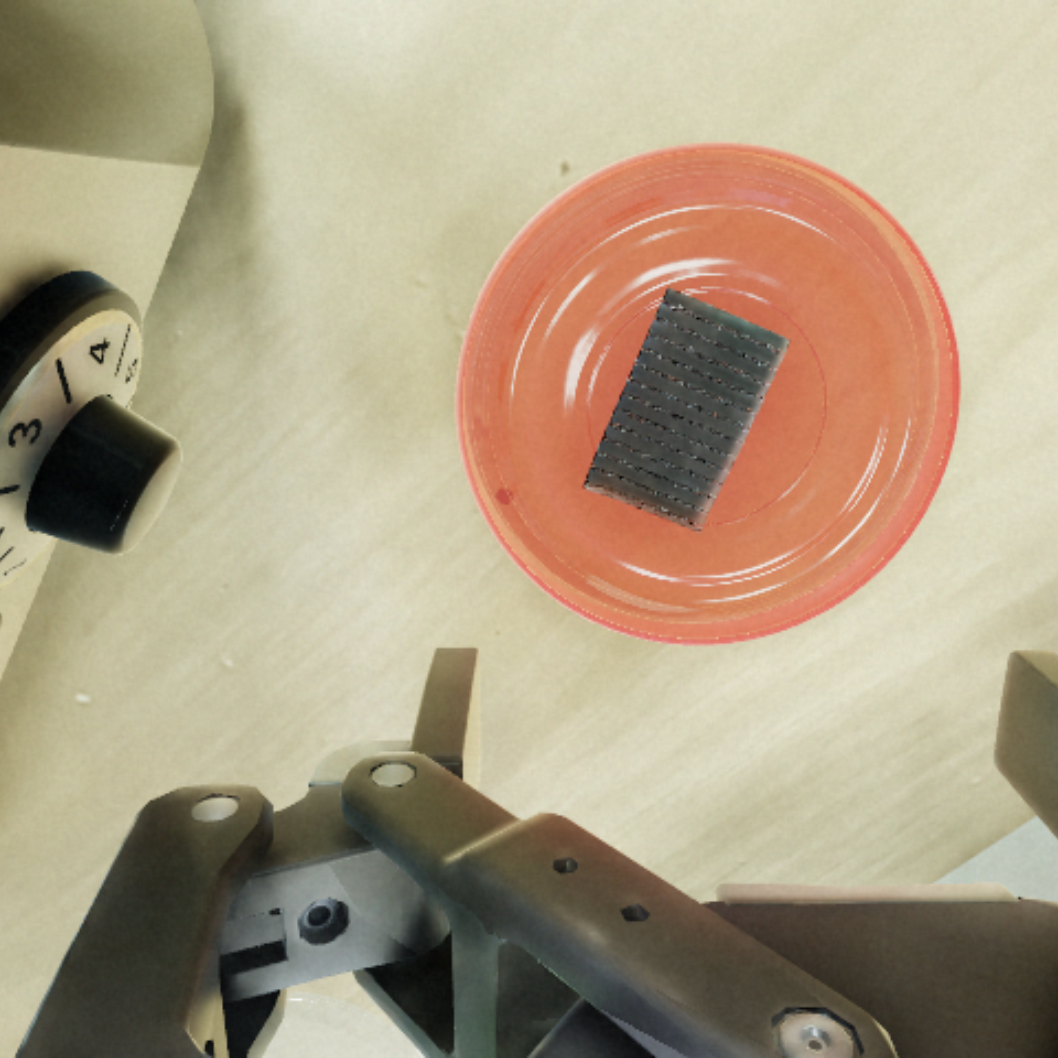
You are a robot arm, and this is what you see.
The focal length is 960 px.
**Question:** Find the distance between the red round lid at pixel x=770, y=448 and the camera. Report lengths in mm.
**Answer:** about 180 mm

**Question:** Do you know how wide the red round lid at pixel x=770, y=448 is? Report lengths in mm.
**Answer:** about 90 mm

